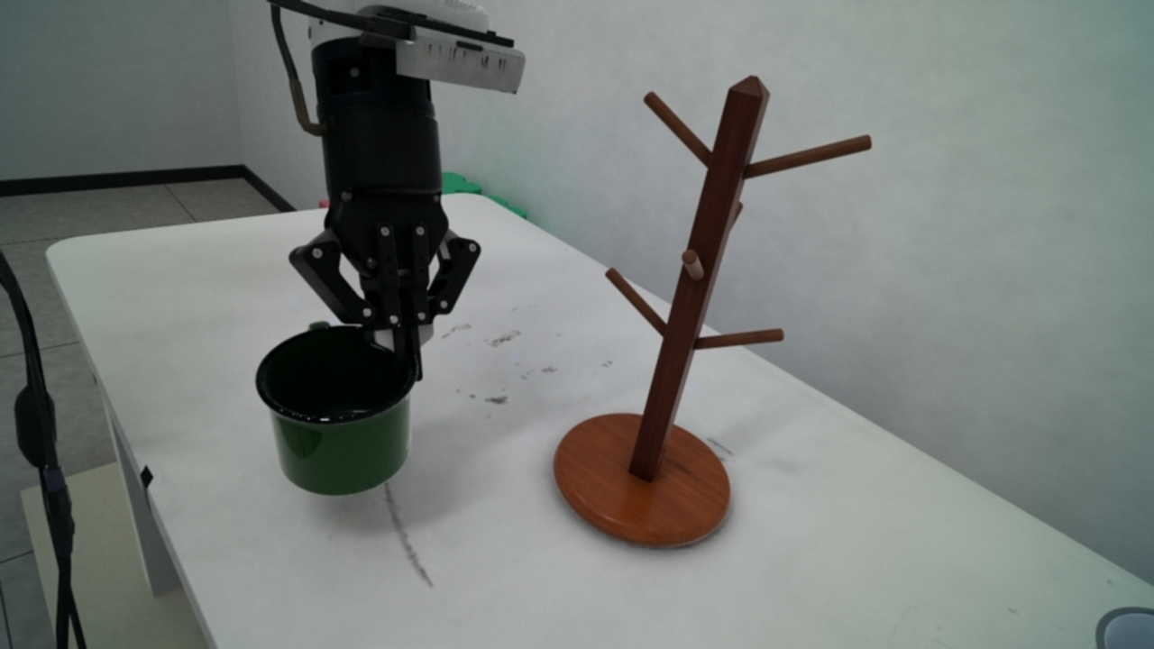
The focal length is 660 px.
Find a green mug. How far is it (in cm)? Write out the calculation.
Pixel: (352, 445)
Edges: (325, 495), (341, 325)
Size in pixels = √((341 − 325)² + (495 − 325)²) = 171 px
Actual size ≈ 11.4 cm
Depth = focal length × actual size ÷ size in pixels = 660 × 11.4 ÷ 171 = 44.0 cm
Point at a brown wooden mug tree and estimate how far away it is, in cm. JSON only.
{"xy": [650, 498], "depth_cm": 51.2}
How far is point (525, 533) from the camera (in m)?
0.488
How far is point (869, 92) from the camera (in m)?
0.779
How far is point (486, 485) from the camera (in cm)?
52.4
